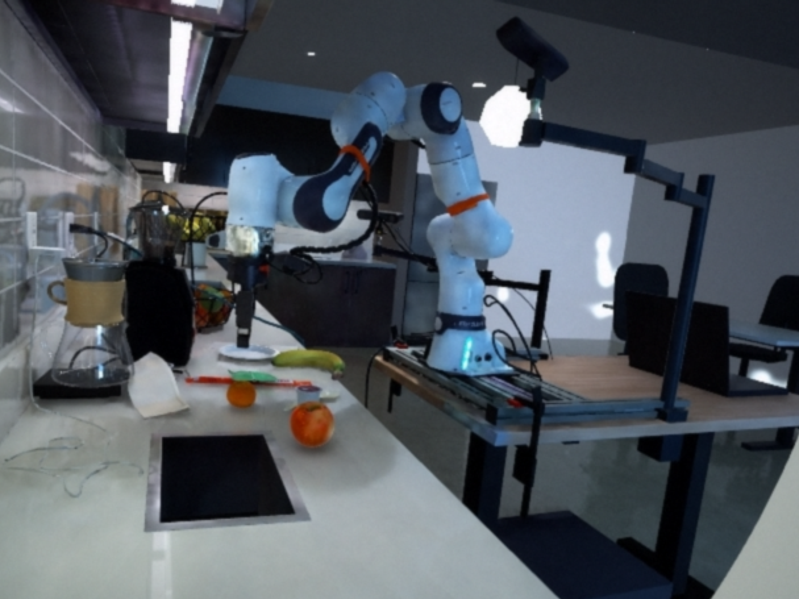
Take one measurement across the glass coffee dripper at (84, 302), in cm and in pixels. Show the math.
Physical size ~ 7.3 cm
Edge pixels: (84, 323), (86, 281)
Apparent size = sqrt((86 - 84)**2 + (323 - 281)**2) = 42 px
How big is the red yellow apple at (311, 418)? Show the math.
Physical size ~ 6.8 cm
Edge pixels: (311, 401), (311, 447)
Apparent size = 447 - 401 = 46 px
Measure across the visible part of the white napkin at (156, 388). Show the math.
Physical size ~ 8.4 cm
Edge pixels: (131, 401), (175, 379)
Apparent size = sqrt((175 - 131)**2 + (401 - 379)**2) = 49 px
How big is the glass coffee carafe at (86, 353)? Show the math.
Physical size ~ 15.6 cm
Edge pixels: (45, 353), (131, 353)
Apparent size = 131 - 45 = 86 px
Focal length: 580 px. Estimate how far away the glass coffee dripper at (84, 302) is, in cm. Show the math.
Depth = focal length * physical size / apparent size = 580 * 7.3 / 42 = 100.8 cm
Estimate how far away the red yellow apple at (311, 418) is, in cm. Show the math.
Depth = focal length * physical size / apparent size = 580 * 6.8 / 46 = 85.7 cm
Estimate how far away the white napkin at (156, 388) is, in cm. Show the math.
Depth = focal length * physical size / apparent size = 580 * 8.4 / 49 = 99.4 cm
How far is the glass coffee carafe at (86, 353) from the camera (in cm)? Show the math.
Depth = focal length * physical size / apparent size = 580 * 15.6 / 86 = 105.2 cm
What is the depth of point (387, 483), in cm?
78.9
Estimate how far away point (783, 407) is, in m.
1.516
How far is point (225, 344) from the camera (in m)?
1.558
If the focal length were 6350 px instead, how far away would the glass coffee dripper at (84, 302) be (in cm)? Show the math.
Depth = focal length * physical size / apparent size = 6350 * 7.3 / 42 = 1103.7 cm
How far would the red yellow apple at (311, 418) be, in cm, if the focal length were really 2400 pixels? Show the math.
Depth = focal length * physical size / apparent size = 2400 * 6.8 / 46 = 354.8 cm
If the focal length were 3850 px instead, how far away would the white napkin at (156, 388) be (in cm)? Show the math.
Depth = focal length * physical size / apparent size = 3850 * 8.4 / 49 = 660.0 cm
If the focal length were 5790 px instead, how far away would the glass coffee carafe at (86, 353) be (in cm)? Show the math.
Depth = focal length * physical size / apparent size = 5790 * 15.6 / 86 = 1050.3 cm
